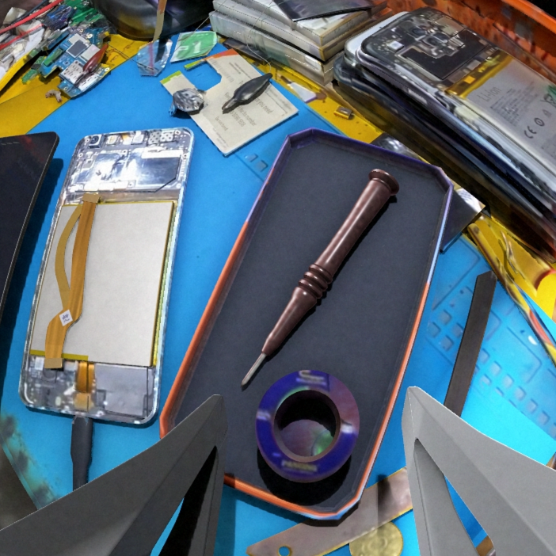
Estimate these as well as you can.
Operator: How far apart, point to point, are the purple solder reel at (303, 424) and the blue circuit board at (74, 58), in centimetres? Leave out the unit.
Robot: 29.6
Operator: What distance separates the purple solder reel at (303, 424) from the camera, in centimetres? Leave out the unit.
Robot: 16.5
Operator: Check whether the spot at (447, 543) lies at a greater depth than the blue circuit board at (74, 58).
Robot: No.
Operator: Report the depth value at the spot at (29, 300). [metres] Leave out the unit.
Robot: 0.201
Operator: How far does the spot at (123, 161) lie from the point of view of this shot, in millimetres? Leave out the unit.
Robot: 221
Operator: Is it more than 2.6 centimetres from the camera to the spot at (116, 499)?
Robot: Yes.
